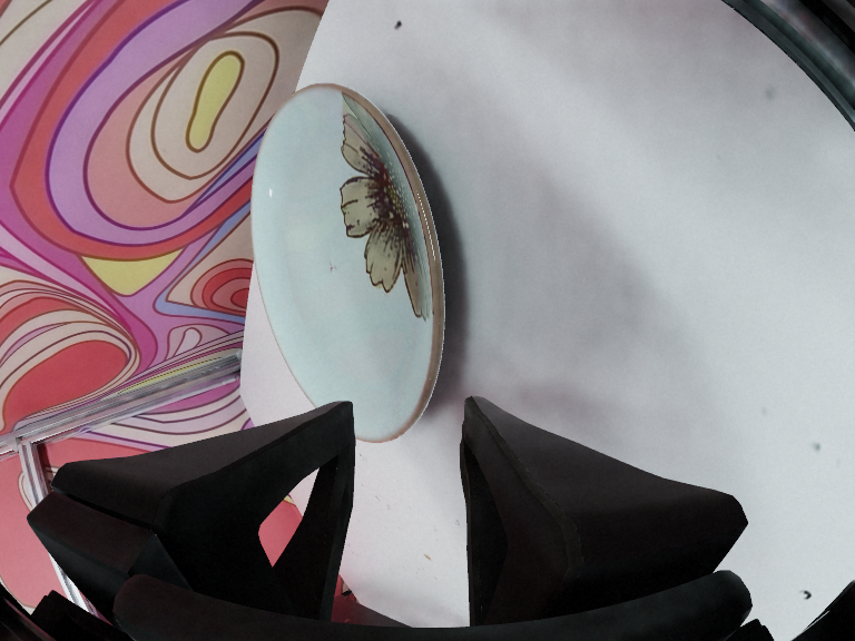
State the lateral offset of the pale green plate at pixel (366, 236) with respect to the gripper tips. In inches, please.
left 0.9 in
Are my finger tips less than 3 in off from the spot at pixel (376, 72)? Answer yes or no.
no
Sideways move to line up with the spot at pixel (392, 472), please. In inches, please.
left 0.7 in
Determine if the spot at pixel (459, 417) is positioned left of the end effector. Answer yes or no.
no
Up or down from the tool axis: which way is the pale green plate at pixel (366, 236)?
up
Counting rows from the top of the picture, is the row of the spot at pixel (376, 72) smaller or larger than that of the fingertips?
smaller
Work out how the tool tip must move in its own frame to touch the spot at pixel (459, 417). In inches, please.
right 0.8 in, down 1.6 in and forward 2.5 in
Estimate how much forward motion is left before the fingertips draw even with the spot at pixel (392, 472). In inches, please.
4.3 in
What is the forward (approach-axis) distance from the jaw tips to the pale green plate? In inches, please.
3.5 in
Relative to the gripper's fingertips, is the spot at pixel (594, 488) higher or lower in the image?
lower
